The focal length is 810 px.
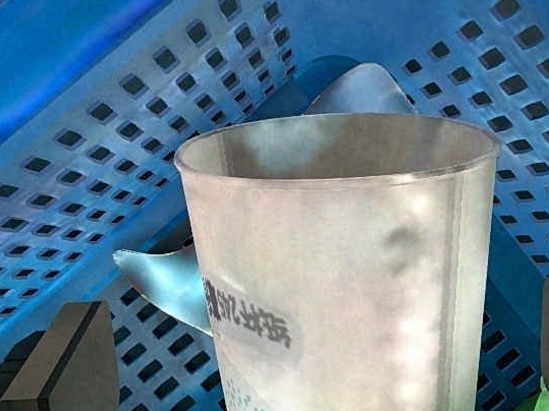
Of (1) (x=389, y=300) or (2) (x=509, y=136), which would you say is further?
(2) (x=509, y=136)

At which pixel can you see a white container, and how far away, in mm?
[378, 346], 161 mm

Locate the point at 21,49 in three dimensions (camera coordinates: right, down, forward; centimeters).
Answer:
(-4.0, -2.5, 12.9)

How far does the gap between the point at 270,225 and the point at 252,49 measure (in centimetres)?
4.6

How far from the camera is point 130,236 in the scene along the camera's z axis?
0.232 metres

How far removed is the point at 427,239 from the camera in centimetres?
15.5

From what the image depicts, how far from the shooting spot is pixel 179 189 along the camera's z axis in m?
0.230

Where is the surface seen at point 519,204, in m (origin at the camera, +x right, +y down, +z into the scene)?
(0.064, 0.000, 0.209)

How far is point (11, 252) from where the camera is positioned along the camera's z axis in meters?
0.236

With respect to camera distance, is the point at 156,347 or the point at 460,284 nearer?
the point at 460,284

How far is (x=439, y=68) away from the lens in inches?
7.50

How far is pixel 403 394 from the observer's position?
0.166m

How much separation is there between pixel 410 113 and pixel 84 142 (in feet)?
0.302

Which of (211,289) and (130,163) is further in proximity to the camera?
(130,163)

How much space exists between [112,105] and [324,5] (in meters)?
0.059

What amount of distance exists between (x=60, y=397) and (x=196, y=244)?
0.066 meters

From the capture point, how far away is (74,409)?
0.401ft

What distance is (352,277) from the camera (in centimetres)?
15.5
